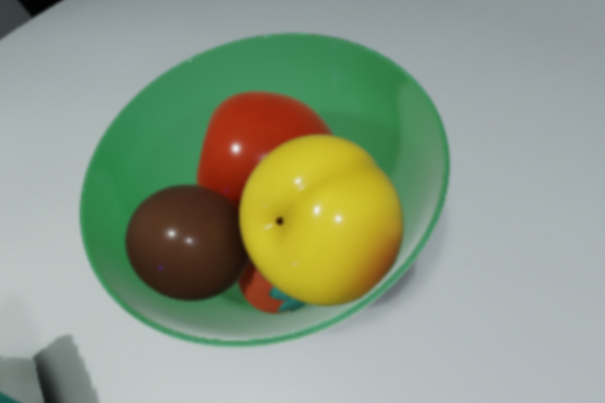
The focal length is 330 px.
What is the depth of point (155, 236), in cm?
12.6
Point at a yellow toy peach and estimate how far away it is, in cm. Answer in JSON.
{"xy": [332, 202], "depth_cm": 9.8}
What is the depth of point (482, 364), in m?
0.152
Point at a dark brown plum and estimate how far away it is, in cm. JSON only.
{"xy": [171, 225], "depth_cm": 12.5}
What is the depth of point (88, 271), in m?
0.226
